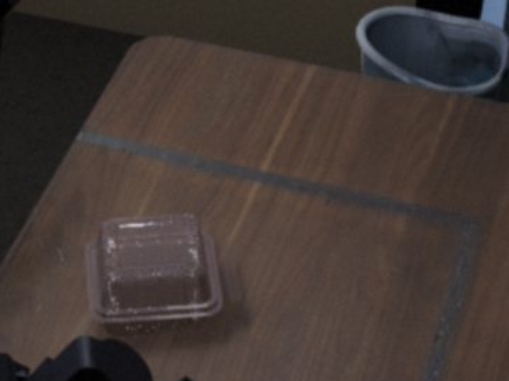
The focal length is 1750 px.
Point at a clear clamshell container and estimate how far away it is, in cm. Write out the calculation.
Pixel: (163, 262)
Edges: (86, 275), (236, 272)
Apparent span = sqrt((236 - 86)**2 + (275 - 272)**2) = 150 px
Real span ~ 15.3 cm
Depth = focal length * real span / apparent span = 1750 * 15.3 / 150 = 178.5 cm
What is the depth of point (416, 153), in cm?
199.2
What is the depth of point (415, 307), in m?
1.806
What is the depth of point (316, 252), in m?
1.868
